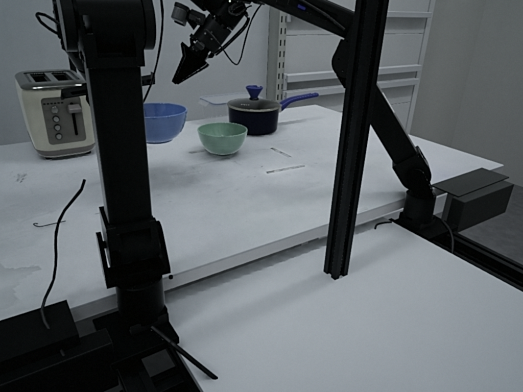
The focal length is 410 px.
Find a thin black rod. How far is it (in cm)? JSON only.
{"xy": [182, 350], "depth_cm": 49.6}
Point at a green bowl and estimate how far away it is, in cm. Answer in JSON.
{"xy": [234, 133], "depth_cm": 113.1}
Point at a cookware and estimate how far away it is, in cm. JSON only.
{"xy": [254, 102], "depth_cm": 123.1}
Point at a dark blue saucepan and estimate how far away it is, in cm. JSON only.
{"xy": [263, 121], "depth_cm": 121.8}
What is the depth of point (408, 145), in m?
0.817
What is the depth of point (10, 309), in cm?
53.2
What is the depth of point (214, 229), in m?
0.733
